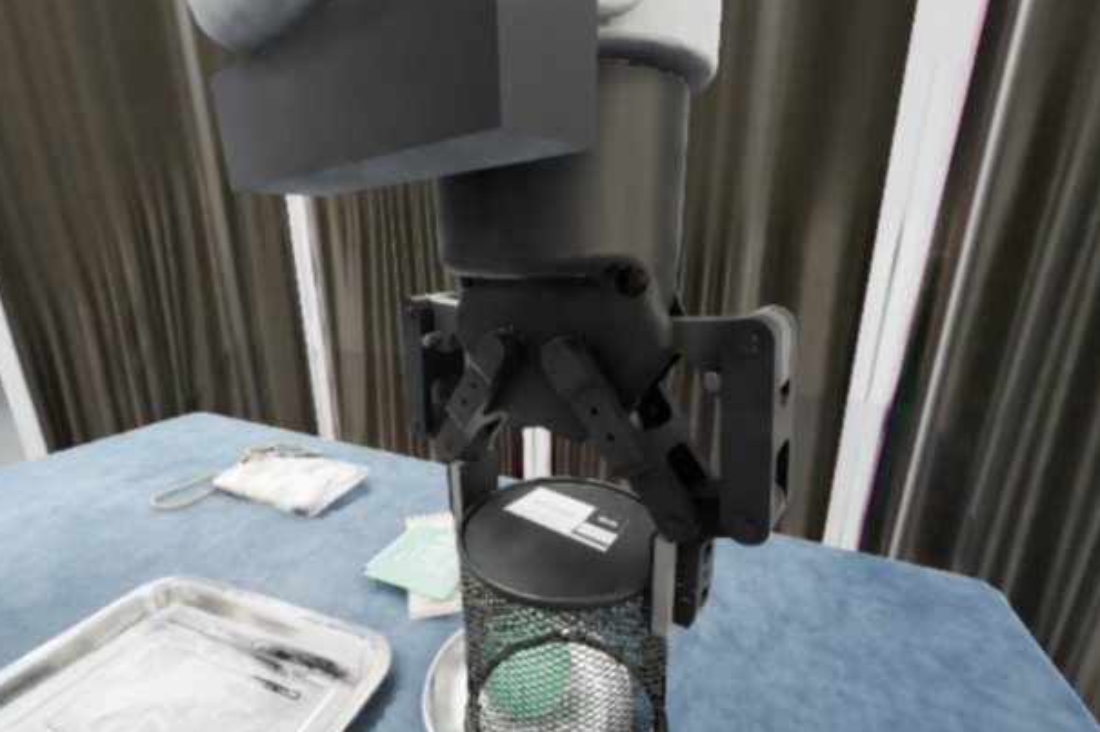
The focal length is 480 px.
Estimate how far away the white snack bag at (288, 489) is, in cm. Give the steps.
Actual size ≈ 6.9 cm
Endpoints: (285, 510), (294, 457)
Apparent size = √((294 − 285)² + (510 − 457)²) = 54 px
Distance = focal length × actual size / apparent size = 480 × 6.9 / 54 = 61.3 cm
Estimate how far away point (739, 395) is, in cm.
11.8
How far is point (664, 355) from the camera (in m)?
0.132
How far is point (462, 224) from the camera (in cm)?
12.8
